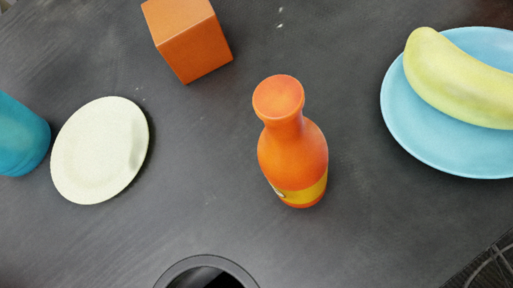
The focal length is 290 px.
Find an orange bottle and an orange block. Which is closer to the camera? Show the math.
Orange bottle: pixel (308, 160), depth ~ 11.7 cm
Orange block: pixel (189, 43), depth ~ 20.6 cm
Comparison: 11.7 < 20.6
Closer: orange bottle
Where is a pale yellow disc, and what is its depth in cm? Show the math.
Position in the image: (89, 143)
Edges: (58, 191), (140, 109)
Size in the image = sqrt((140 - 58)**2 + (191 - 109)**2) = 116 px
Actual size ~ 9.6 cm
Distance = focal length * actual size / size in the image = 290 * 9.6 / 116 = 24.0 cm
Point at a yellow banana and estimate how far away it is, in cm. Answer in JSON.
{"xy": [456, 94], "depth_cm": 15.2}
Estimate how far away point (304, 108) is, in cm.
20.6
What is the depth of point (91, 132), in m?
0.253
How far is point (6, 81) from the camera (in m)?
0.314
